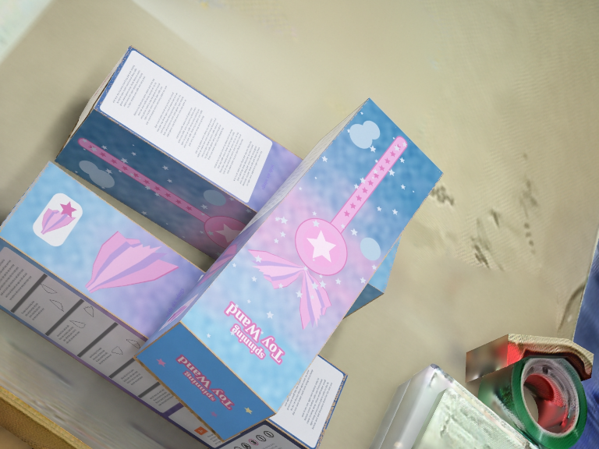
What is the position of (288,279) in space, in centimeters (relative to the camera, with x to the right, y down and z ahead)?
(-0.8, 4.4, 84.9)

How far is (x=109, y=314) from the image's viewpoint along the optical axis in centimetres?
85.0

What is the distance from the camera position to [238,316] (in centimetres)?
80.9

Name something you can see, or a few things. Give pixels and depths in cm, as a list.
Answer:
- toy wand box (249, 353): 80.0 cm

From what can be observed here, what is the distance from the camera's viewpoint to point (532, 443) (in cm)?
110.1

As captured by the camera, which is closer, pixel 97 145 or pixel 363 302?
pixel 97 145

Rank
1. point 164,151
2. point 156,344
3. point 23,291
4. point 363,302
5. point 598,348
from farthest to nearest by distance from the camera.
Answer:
1. point 598,348
2. point 363,302
3. point 164,151
4. point 23,291
5. point 156,344

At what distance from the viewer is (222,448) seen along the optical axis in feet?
3.109

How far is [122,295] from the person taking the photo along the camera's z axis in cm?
86.0

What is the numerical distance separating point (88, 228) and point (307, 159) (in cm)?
22.5

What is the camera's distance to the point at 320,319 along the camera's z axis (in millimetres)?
849

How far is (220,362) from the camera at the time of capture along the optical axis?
30.96 inches

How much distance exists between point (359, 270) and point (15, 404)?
297 millimetres

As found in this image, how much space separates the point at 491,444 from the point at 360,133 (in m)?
0.331

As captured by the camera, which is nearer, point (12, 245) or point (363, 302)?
point (12, 245)

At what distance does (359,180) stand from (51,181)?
0.862 ft

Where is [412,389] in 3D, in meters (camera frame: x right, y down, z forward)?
(0.112, 0.164, 1.058)

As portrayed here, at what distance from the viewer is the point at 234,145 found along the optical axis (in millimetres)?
988
